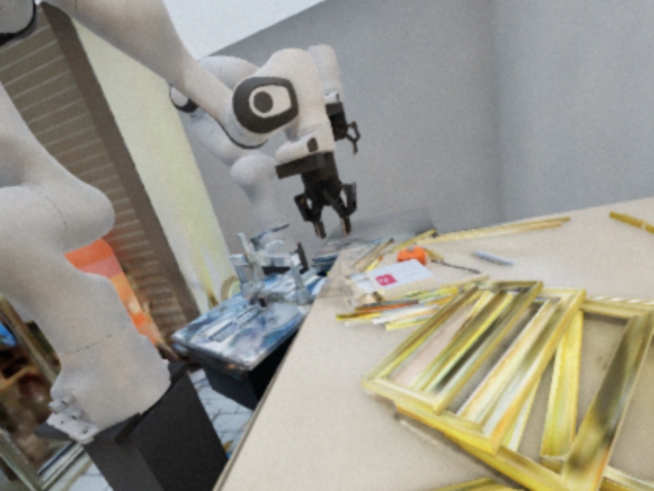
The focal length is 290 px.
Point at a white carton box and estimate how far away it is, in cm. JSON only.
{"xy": [406, 281], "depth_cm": 63.4}
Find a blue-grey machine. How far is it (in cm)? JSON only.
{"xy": [223, 347], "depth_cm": 70.7}
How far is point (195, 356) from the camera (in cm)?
73.9
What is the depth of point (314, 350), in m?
0.54
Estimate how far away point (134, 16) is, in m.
0.41
